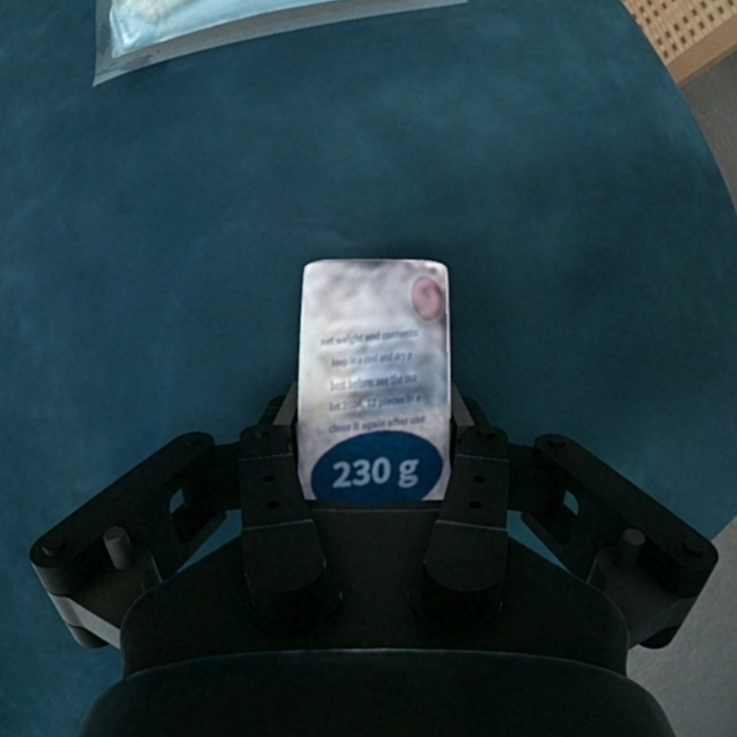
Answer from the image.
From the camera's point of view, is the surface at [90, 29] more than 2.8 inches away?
yes
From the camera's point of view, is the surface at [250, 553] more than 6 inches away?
no
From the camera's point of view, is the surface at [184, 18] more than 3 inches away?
yes
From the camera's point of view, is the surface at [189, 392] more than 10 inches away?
no
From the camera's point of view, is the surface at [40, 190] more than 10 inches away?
no
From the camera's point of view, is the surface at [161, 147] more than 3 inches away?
yes
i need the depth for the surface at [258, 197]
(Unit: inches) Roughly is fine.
6 inches
